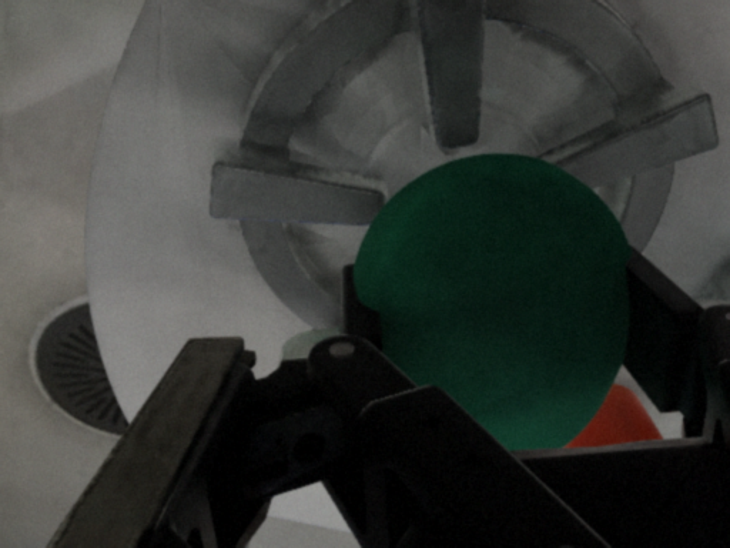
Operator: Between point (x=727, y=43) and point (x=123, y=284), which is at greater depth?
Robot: Point (x=123, y=284)
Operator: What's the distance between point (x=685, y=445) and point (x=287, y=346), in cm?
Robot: 6.9 cm
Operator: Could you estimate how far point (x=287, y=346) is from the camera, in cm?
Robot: 13.1 cm
